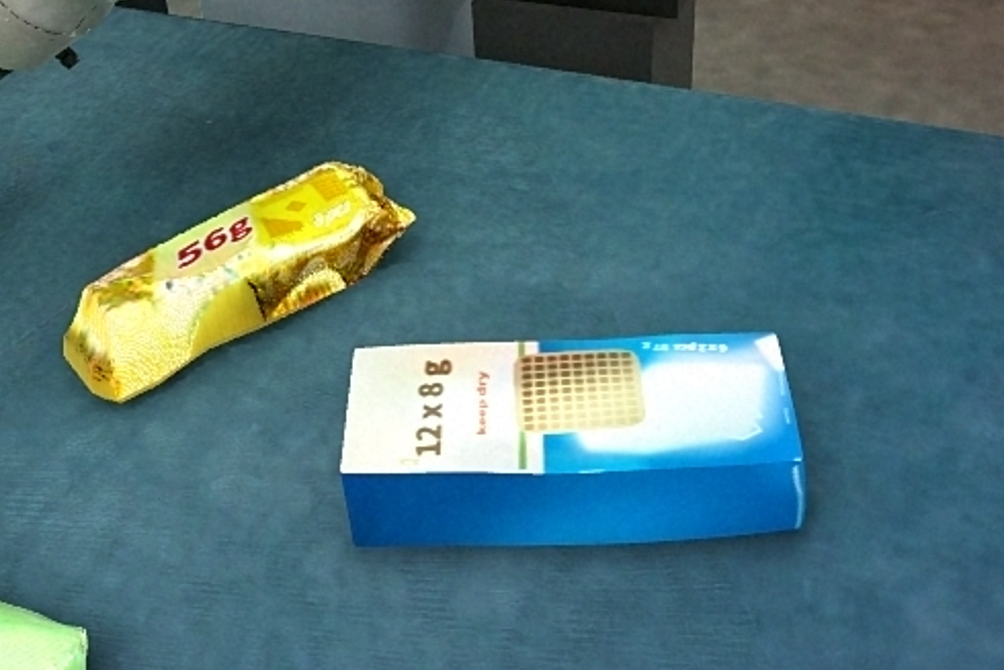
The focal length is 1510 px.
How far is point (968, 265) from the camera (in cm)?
87.0
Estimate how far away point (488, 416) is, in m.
0.73
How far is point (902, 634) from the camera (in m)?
0.68
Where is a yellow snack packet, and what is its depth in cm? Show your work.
Pixel: (263, 277)
Edges: (70, 360), (386, 196)
Apparent span = √((386 − 70)² + (360 − 196)²) = 356 px
True span ≈ 20.5 cm
Depth = focal length × true span / apparent span = 1510 × 20.5 / 356 = 87.0 cm
